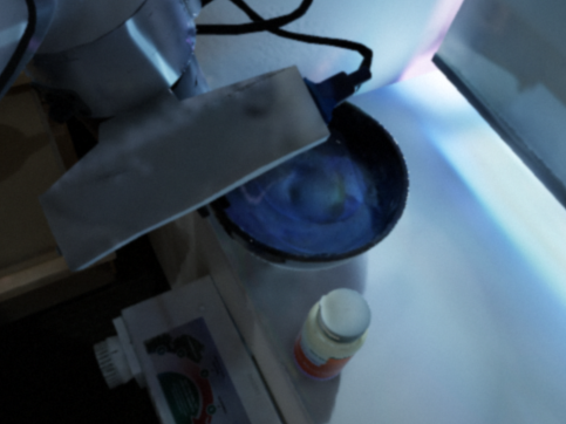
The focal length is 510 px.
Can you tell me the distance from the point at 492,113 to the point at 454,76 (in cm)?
6.9

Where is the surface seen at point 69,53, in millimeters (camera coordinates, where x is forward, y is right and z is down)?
(209, -87, -65)

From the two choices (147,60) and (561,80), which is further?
(561,80)

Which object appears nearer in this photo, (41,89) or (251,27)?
(41,89)

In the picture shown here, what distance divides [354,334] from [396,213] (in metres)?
0.12

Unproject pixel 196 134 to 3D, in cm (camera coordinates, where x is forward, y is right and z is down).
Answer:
(23.0, -3.9, -3.5)

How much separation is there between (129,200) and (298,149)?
0.08m

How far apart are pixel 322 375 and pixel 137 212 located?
0.903ft

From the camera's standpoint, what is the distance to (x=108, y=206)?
227 millimetres

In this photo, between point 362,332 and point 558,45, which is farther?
point 558,45

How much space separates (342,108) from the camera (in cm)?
50.2

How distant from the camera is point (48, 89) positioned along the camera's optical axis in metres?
0.23

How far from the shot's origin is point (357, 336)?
0.38 metres

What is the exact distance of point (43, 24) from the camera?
17.0 cm

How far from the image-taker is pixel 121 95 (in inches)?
9.28

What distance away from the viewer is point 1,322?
110.3 cm

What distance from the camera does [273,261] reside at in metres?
0.41
